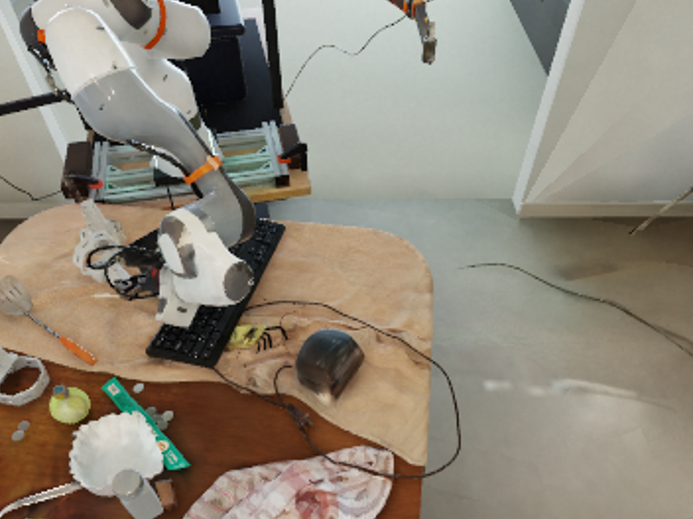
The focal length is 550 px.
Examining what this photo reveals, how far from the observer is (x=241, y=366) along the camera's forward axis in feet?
3.473

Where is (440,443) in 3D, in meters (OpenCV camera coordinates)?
(0.315, 0.626, 1.786)

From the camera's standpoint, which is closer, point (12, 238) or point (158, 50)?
point (158, 50)

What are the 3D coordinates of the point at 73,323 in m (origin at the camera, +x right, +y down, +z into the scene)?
(-0.562, 0.139, 1.141)

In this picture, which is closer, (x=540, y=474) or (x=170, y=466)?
(x=170, y=466)

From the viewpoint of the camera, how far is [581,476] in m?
1.700

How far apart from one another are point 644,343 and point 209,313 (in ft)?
5.740

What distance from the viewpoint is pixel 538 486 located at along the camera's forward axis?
1675mm

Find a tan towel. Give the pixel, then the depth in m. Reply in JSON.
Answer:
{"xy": [335, 266], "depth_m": 1.269}

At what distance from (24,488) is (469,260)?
6.293 feet

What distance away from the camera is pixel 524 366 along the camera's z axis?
2.018 m

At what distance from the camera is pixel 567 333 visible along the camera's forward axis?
84.11 inches

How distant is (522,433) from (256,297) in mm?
1130

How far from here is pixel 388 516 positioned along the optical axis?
2.799ft

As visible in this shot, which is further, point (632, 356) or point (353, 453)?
point (632, 356)

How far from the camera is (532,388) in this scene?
1.948m

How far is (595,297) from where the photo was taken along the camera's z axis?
7.462ft

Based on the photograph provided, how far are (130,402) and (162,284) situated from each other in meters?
0.225
